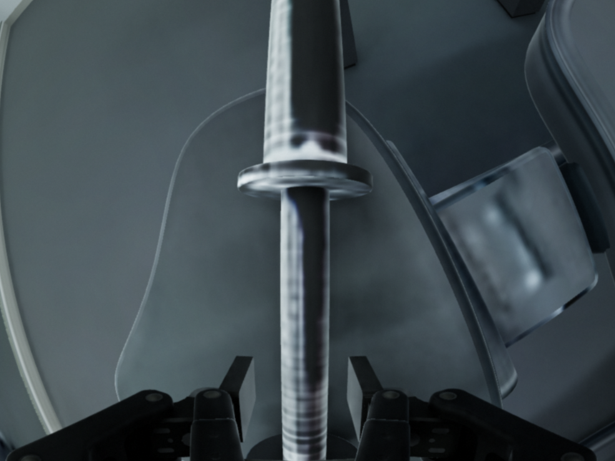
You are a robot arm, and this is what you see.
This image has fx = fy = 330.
**Is pixel (285, 156) more remote from the camera than pixel (250, 361)?**
yes

**is pixel (231, 178) nearer to camera compared to the silver barbell bar at (295, 87)**
no

**What's the camera's distance to pixel (305, 133) in cm?**
15.2 cm

**Distance from camera: which is greater, pixel (290, 287) or pixel (173, 229)?**
pixel (173, 229)

**Please tell me the depth of pixel (121, 433) as seen from the camera. (in cm)**
6.7 cm

